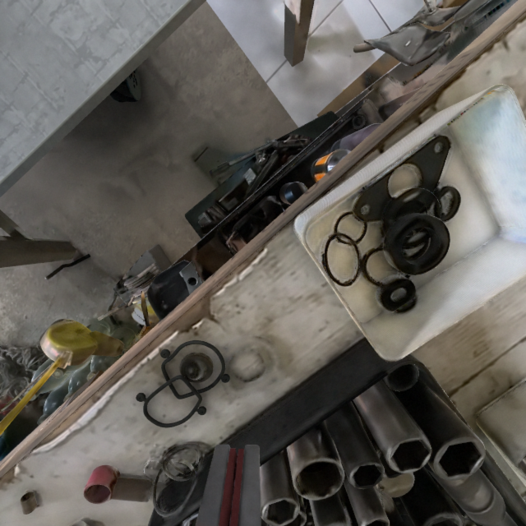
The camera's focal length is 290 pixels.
left or right from the jaws to the flat black rubber seal seen at (403, 196): right
gripper-closest of the point at (508, 349) and the deep socket seen at (393, 442): deep socket seen at (393, 442)
required lateral move for the point at (465, 195): right
fingertip distance (the point at (256, 286)) (cm): 9.6
